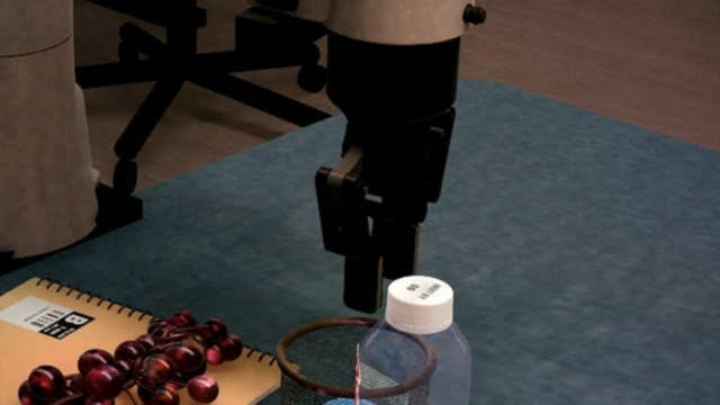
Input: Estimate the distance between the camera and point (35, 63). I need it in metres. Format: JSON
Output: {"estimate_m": 1.323}
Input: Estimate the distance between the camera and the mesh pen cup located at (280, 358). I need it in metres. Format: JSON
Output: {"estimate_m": 1.057}
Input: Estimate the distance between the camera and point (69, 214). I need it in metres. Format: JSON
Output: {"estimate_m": 1.374}
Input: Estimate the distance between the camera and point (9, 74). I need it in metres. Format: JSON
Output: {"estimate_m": 1.316}
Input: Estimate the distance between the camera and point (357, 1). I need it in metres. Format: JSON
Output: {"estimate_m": 1.076}
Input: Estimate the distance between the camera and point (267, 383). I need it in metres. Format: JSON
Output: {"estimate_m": 1.212}
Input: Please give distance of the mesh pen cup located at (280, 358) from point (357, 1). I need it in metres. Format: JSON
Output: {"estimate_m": 0.196}
